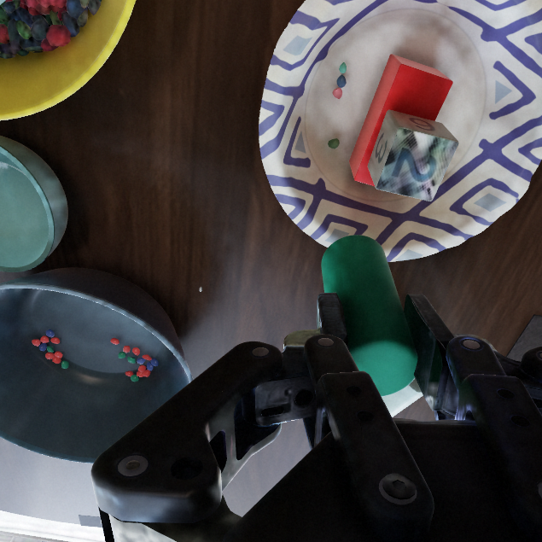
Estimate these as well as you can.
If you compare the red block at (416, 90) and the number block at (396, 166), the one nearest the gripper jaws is the number block.
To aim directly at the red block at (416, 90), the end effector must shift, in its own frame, up.
